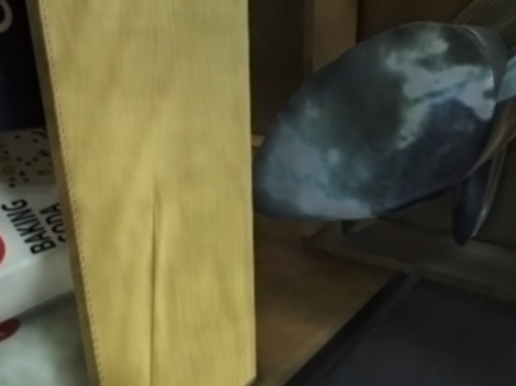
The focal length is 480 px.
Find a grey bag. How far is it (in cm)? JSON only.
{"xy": [427, 75], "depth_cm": 27.3}
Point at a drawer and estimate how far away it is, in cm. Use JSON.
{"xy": [162, 358], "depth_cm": 22.9}
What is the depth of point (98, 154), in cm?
17.8
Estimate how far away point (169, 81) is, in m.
0.199
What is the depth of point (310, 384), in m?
0.356
